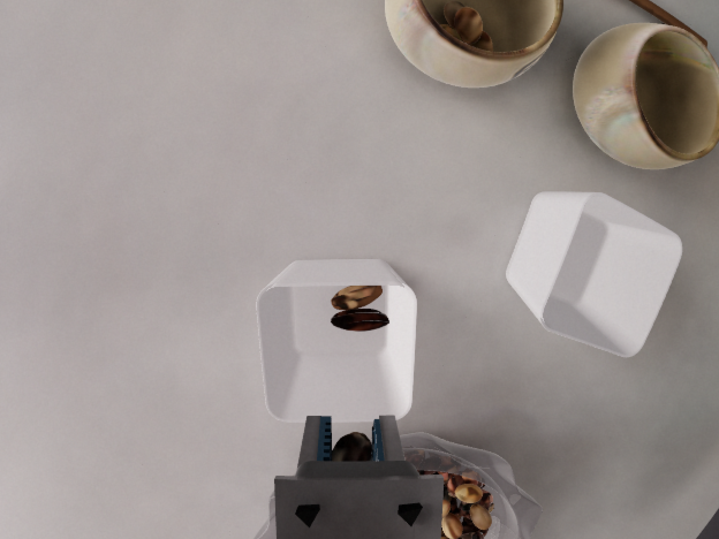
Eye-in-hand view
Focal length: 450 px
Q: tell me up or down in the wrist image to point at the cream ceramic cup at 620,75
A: up
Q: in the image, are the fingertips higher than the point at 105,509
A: yes
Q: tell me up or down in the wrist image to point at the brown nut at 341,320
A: up
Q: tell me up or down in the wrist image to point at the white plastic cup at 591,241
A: up
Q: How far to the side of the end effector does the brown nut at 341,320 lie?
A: 0.4 centimeters left
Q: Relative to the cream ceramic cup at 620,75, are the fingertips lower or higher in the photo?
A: lower
